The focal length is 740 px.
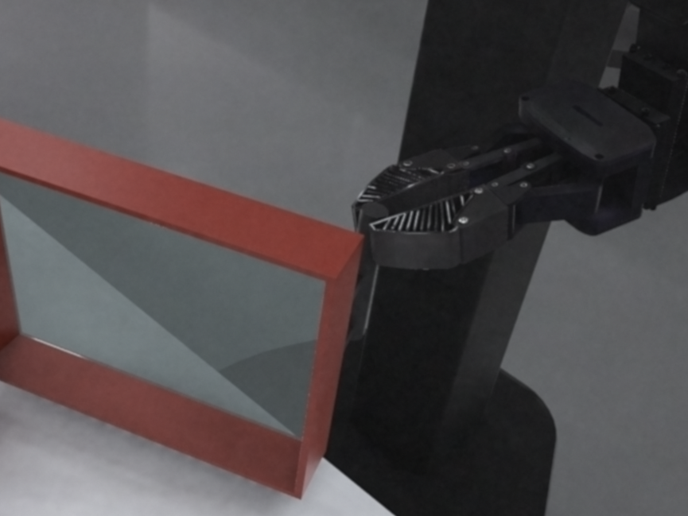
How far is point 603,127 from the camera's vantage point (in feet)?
1.359

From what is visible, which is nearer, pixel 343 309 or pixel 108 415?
pixel 343 309

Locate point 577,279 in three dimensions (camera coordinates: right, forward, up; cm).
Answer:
(64.3, 202.9, -5.9)

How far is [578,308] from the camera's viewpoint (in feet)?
6.310

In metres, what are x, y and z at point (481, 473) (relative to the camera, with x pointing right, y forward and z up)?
(0.203, 1.089, -0.318)

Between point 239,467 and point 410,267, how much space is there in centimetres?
17.0

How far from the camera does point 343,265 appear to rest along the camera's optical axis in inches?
14.05

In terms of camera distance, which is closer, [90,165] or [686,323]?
[90,165]

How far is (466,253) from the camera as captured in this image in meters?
0.397

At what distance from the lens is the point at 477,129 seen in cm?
75.7

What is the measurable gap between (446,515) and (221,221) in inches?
30.75

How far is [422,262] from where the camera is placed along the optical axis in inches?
15.64

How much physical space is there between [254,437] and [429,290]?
45.8 cm

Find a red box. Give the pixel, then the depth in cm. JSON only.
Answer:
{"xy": [133, 253], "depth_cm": 44.2}

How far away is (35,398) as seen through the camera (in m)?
0.520

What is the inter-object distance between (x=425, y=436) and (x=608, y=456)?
69.3cm

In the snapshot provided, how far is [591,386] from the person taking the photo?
1695 millimetres

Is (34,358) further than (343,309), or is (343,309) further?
(34,358)
